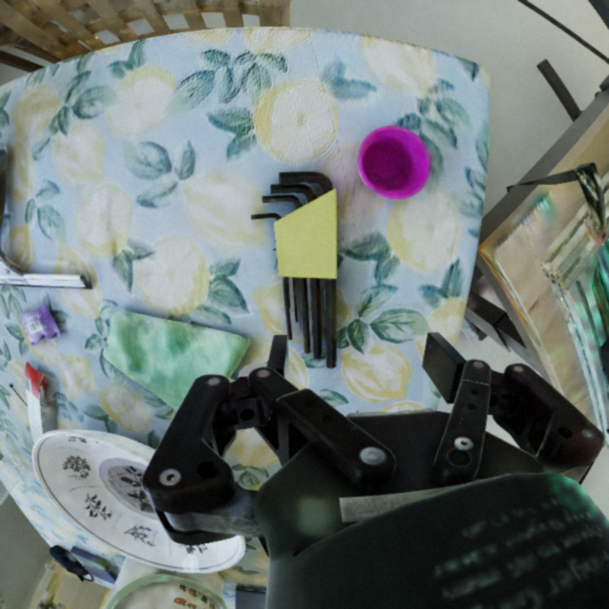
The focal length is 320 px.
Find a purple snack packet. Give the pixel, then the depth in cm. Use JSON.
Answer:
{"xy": [48, 328], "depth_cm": 28.9}

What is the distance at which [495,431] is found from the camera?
132.2cm

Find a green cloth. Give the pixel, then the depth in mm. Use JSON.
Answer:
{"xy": [148, 343], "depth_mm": 291}

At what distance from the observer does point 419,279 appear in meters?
0.284

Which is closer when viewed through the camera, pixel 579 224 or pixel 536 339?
pixel 579 224

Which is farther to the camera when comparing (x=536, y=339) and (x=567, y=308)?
(x=536, y=339)

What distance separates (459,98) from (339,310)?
239 millimetres

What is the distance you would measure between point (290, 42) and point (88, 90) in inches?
8.36

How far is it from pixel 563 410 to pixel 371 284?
0.707 ft

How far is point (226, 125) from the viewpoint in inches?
9.44

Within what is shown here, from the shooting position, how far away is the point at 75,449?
338 millimetres

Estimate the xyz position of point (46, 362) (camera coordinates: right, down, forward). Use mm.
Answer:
(-346, 77, 318)

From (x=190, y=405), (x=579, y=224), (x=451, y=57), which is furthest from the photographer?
(x=579, y=224)

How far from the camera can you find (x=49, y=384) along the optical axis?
319 mm

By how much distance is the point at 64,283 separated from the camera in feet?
0.908

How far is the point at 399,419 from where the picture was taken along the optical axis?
9.2cm

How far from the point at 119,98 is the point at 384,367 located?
0.386 meters

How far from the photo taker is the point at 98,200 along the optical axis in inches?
10.13

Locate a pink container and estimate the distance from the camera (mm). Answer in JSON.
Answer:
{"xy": [393, 166], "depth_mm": 249}

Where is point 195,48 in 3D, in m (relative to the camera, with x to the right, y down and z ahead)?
(-0.101, -0.239, 0.213)
